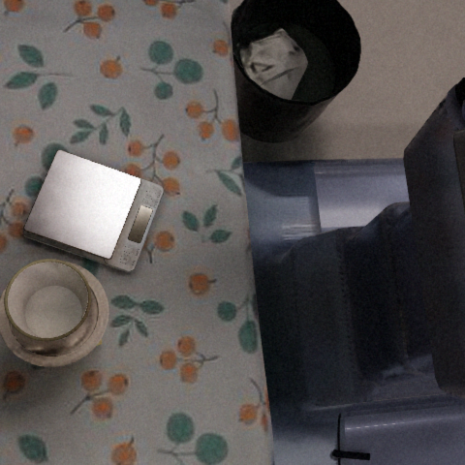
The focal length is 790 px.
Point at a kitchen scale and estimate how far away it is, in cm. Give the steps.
Position in the image: (116, 222)
Opposite edges: (38, 191), (149, 231)
Apparent size = √((149 - 38)² + (231 - 191)²) = 118 px
Actual size ≈ 12.4 cm
Distance from the camera = focal length · actual size / apparent size = 790 · 12.4 / 118 = 83.0 cm
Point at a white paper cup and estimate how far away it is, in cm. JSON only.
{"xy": [63, 296], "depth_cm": 77.0}
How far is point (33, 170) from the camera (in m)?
0.874
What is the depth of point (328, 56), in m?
1.665
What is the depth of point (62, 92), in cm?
90.4
